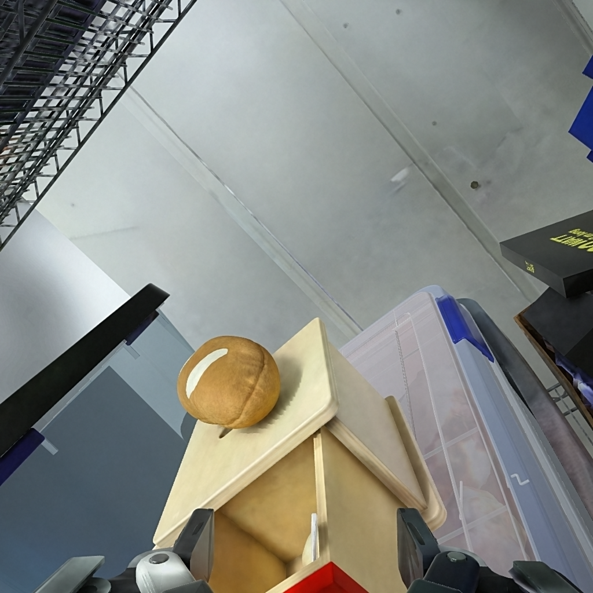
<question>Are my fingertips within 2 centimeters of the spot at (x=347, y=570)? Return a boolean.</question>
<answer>false</answer>
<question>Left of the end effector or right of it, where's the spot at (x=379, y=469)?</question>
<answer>right</answer>
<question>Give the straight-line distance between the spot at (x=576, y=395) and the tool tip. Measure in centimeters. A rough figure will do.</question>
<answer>about 38 centimeters</answer>
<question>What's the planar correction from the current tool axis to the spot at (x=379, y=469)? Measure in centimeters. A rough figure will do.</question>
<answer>right by 5 centimeters; down by 1 centimeter</answer>
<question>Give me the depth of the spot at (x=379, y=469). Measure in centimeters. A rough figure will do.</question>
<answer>about 28 centimeters</answer>
